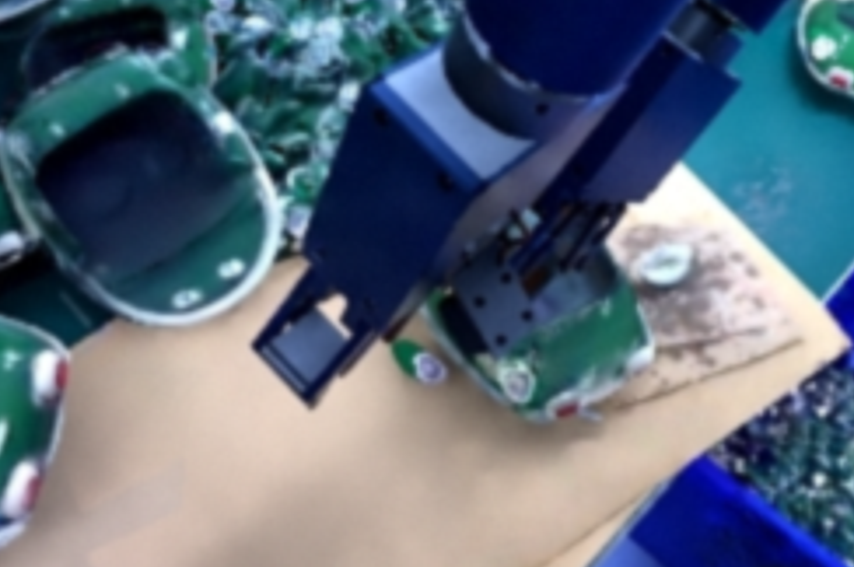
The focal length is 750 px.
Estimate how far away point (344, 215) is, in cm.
22.1
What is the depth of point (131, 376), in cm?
45.5
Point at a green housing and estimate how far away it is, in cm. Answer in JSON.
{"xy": [159, 229], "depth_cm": 48.0}
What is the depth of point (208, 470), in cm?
43.1
